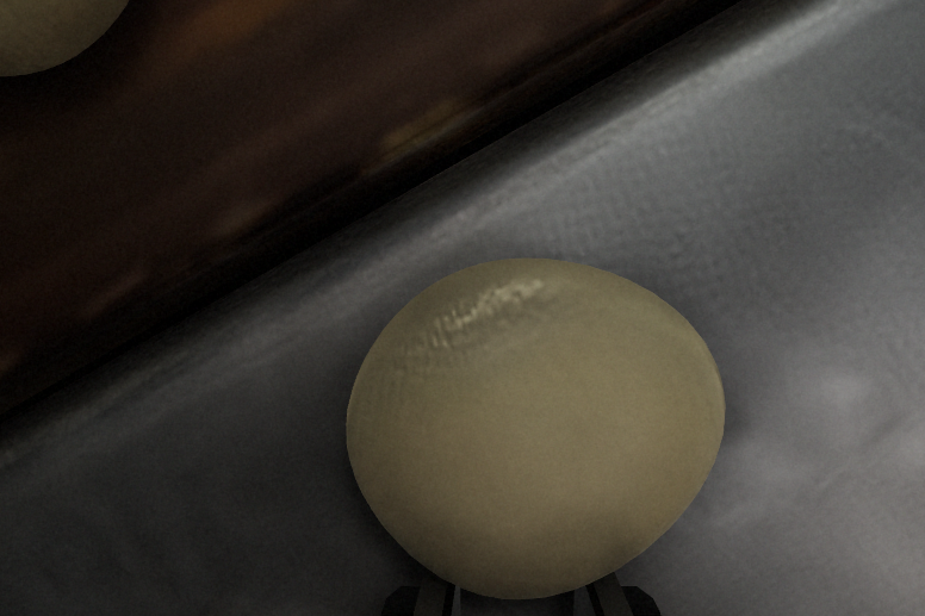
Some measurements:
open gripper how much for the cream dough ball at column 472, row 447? 6.1 cm
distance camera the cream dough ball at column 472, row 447 10.4 cm
